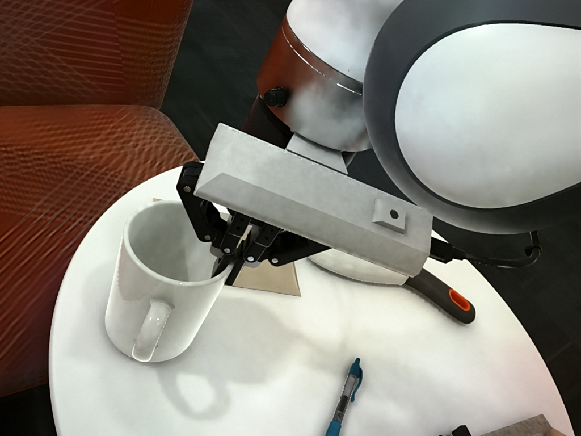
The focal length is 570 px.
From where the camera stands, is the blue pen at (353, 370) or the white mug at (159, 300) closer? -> the white mug
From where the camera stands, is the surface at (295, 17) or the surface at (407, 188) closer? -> the surface at (407, 188)
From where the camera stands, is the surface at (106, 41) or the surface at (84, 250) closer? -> the surface at (84, 250)
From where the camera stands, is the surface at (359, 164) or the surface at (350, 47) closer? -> the surface at (350, 47)
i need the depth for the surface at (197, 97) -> 2141 mm
